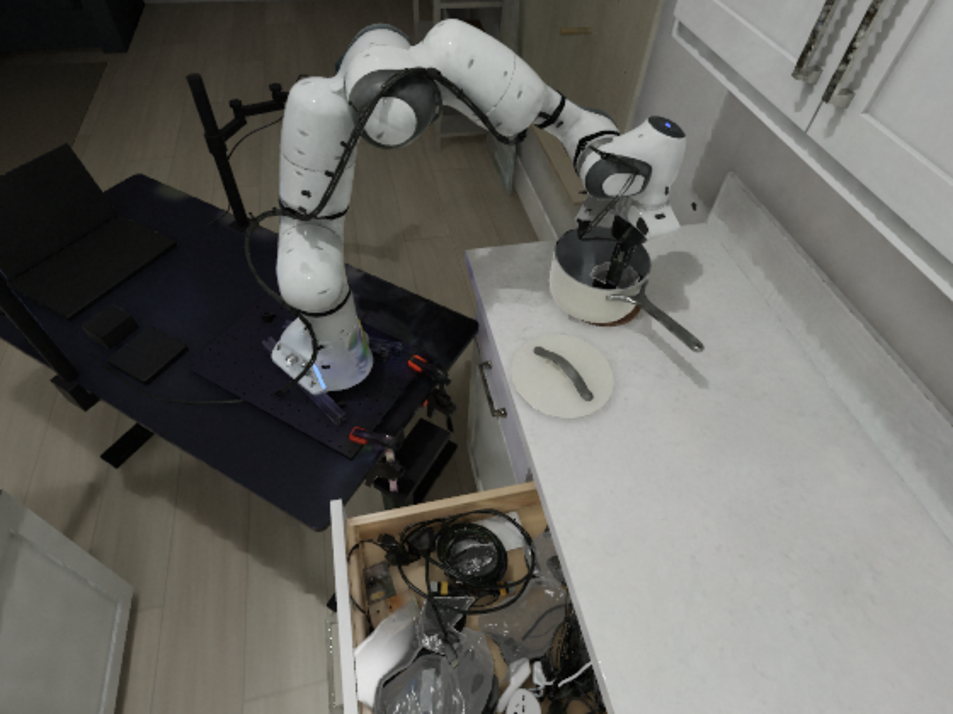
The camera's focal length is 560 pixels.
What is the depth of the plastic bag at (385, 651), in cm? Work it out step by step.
Real span ≈ 7.6 cm
Endpoints: (365, 637), (407, 666)
Span in pixels = √((407 - 365)² + (666 - 637)²) = 51 px
Distance from the camera = focal length × real span / span in pixels = 560 × 7.6 / 51 = 83.5 cm
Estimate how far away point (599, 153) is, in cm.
91.9
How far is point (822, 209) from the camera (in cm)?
110.3
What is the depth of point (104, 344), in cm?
126.7
